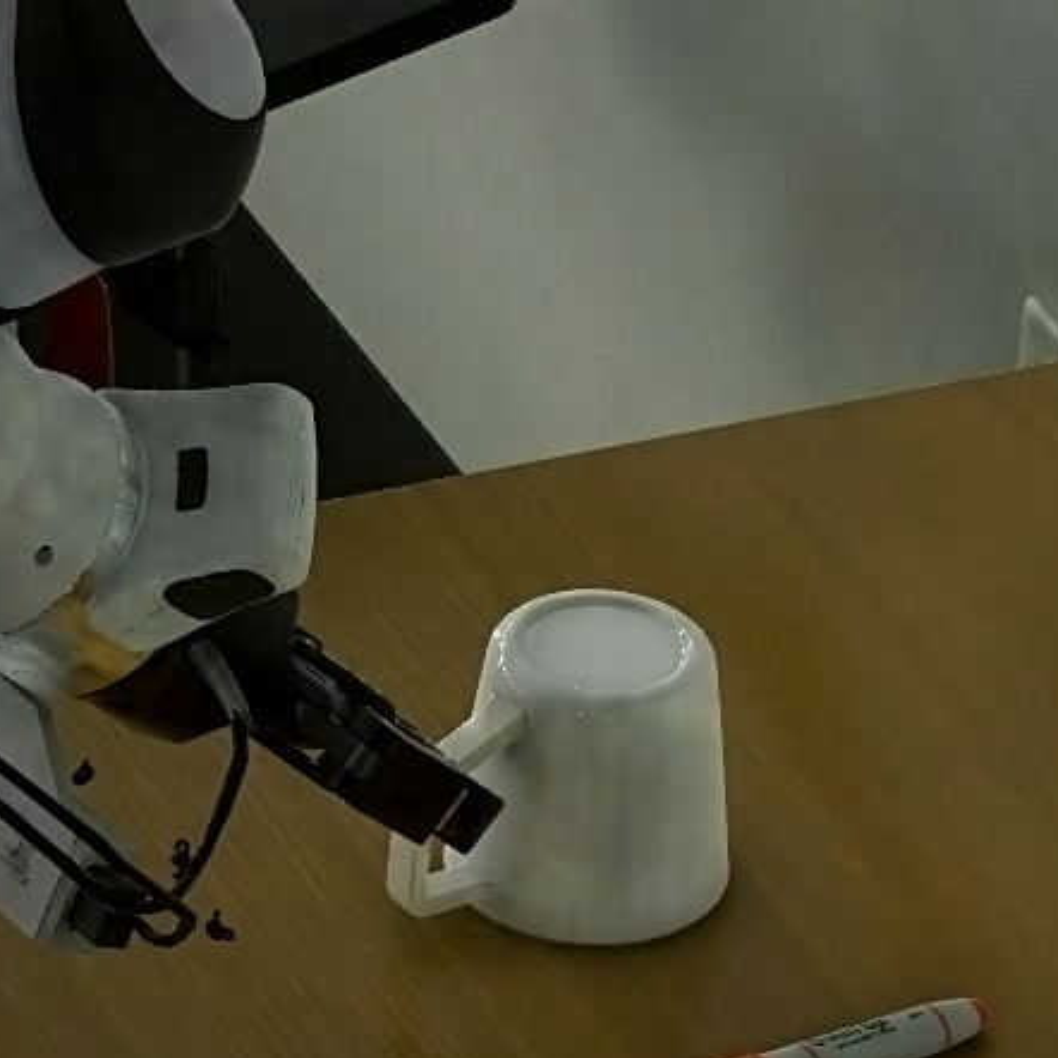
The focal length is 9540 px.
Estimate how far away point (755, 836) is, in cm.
321.8
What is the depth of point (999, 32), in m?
3.969
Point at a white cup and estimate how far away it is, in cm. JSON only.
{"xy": [625, 764], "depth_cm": 312.6}
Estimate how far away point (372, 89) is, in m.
4.602
